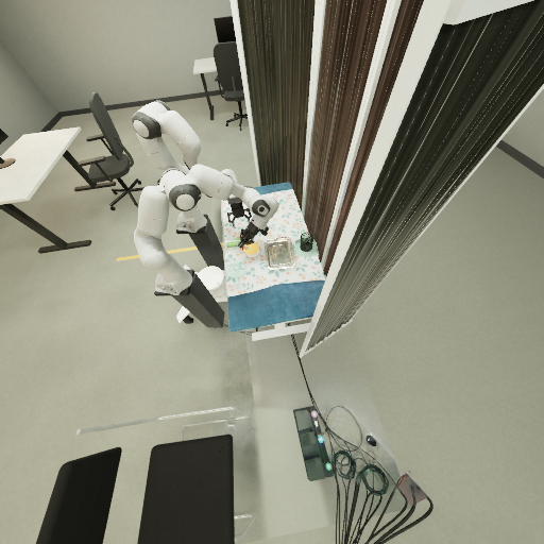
camera distance the metal tray at pixel x=278, y=257 minus pixel x=47, y=525: 0.69 m
viewer distance to pixel x=216, y=454: 1.01 m
pixel x=264, y=270 depth beyond pixel x=189, y=145: 0.31 m
pixel x=277, y=237 distance from viewpoint: 1.41 m
depth reading for pixel x=290, y=225: 1.46 m
pixel x=224, y=227 range from camera: 1.49 m
dist the metal tray at pixel x=278, y=257 to pixel x=277, y=237: 0.18 m
